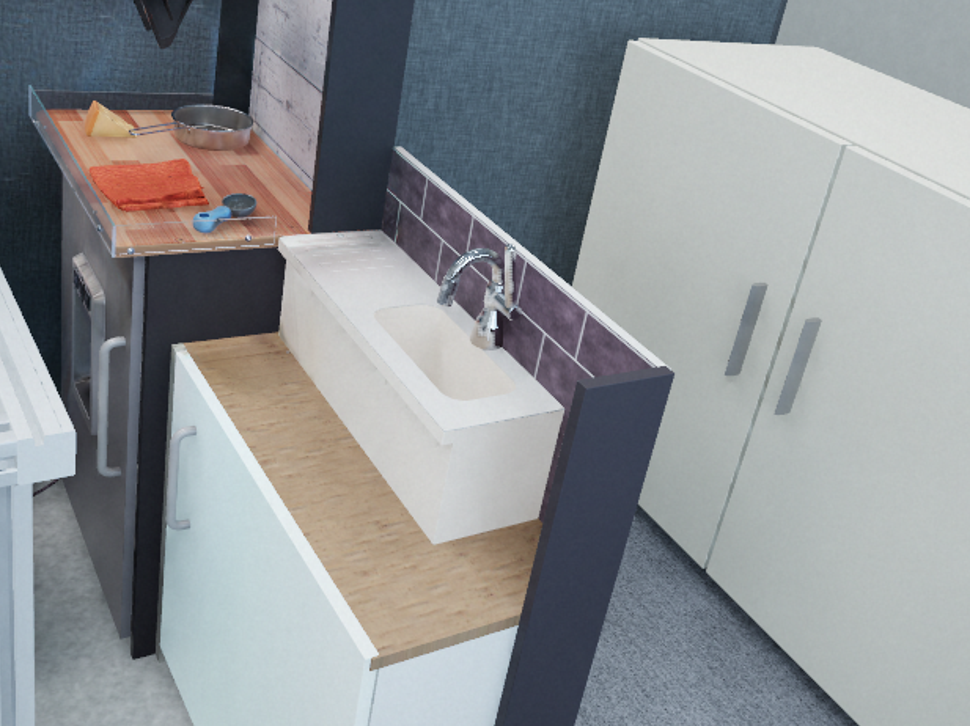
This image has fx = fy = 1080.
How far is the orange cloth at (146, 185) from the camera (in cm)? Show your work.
True size ≈ 10.7 cm
Edge pixels: (100, 190), (199, 181)
Size in the image = √((199 − 100)² + (190 − 181)²) = 99 px
Distance = focal length × true size ÷ size in the image = 1080 × 10.7 ÷ 99 = 116.7 cm
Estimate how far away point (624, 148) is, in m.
1.668
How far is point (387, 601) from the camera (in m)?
0.857
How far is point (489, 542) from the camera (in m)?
0.945
